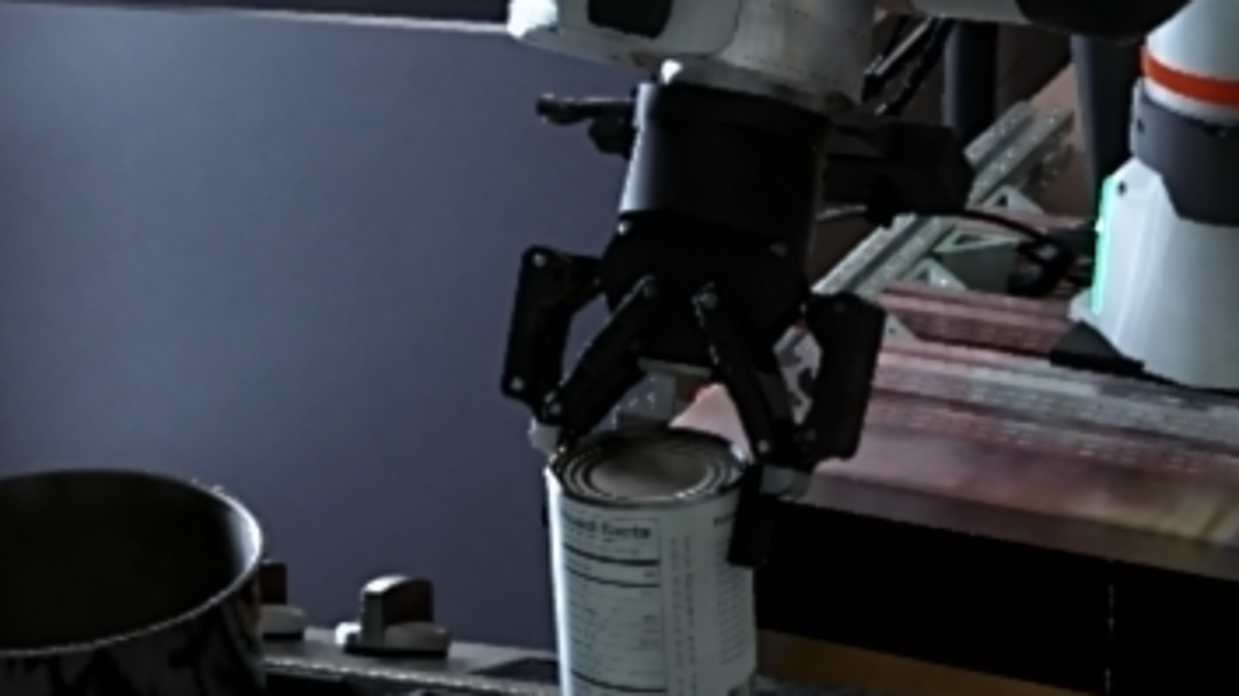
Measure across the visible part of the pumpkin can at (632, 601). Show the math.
Physical size ≈ 7.2 cm
Edge pixels: (556, 605), (751, 597)
Size in the image = sqrt((751 - 556)^2 + (605 - 597)^2) = 195 px
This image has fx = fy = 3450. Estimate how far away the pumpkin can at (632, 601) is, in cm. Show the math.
Distance = focal length * physical size / size in the image = 3450 * 7.2 / 195 = 127.4 cm
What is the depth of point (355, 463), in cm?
285.0
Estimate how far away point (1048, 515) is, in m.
1.750
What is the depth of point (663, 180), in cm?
125.8
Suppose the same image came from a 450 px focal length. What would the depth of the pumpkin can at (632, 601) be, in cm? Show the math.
Distance = focal length * physical size / size in the image = 450 * 7.2 / 195 = 16.6 cm
